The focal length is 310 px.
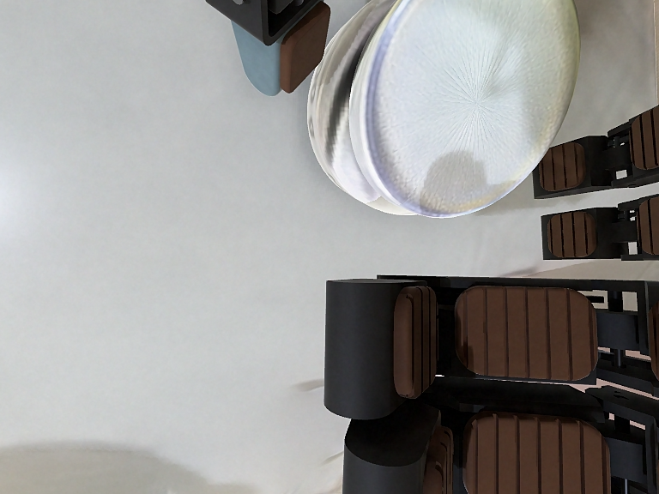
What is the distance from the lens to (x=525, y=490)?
5.7cm

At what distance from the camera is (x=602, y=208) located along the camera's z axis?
11.5 centimetres

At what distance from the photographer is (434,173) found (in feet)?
0.34

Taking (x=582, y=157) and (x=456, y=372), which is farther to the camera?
(x=582, y=157)

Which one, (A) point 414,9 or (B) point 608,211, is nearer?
(A) point 414,9

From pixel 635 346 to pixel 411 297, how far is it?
5.2 cm

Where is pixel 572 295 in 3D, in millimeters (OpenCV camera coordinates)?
(47, 9, 60)

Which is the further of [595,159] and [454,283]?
[595,159]

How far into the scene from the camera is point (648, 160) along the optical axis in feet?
0.31

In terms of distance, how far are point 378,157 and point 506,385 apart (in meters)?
0.07

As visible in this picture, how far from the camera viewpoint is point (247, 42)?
80mm

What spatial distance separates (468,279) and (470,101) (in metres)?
0.06

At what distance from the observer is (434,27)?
0.08 m

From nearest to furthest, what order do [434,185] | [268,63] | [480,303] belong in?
[480,303] < [268,63] < [434,185]

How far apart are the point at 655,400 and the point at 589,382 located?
0.02 meters

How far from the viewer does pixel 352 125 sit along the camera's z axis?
10.1cm

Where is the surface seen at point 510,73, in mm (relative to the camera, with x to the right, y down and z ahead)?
(54, -52, 92)

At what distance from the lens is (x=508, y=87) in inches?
3.71

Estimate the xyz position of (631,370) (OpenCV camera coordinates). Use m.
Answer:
(0.063, 0.026, 0.064)

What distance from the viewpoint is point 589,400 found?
2.52 inches

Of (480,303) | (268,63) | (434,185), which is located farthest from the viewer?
(434,185)

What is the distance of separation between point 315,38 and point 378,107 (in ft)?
0.08

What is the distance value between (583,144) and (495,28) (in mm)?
64
